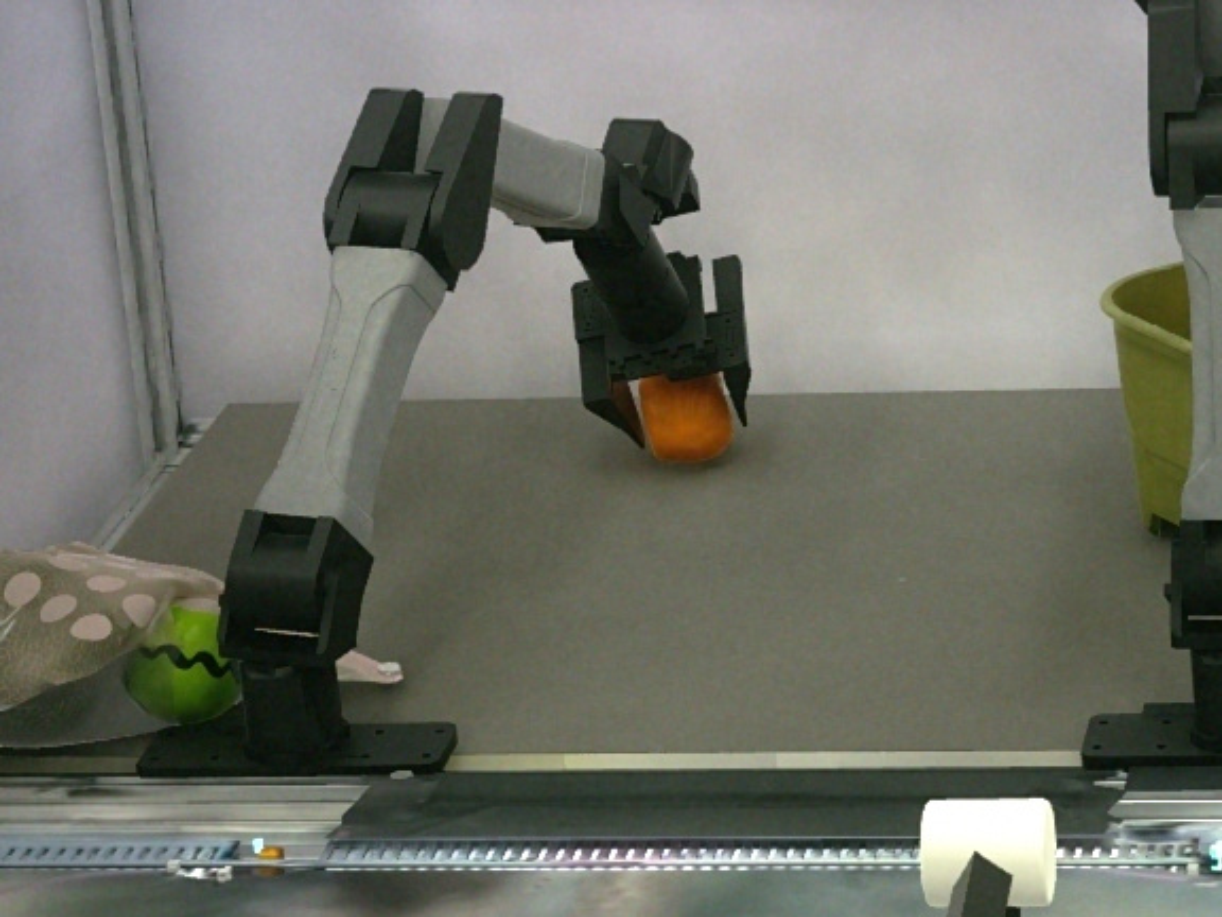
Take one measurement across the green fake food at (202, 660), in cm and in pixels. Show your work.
Real size ≈ 7.3 cm
Endpoints: (202, 611), (202, 721)
Size in pixels = 721 - 611 = 110 px
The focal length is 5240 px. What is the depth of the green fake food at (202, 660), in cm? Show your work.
Depth = focal length × real size / size in pixels = 5240 × 7.3 / 110 = 347.7 cm
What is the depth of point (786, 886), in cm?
313.7
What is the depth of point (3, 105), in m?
3.77
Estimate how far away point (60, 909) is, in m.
3.19
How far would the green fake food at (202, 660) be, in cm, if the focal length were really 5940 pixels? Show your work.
Depth = focal length × real size / size in pixels = 5940 × 7.3 / 110 = 394.2 cm
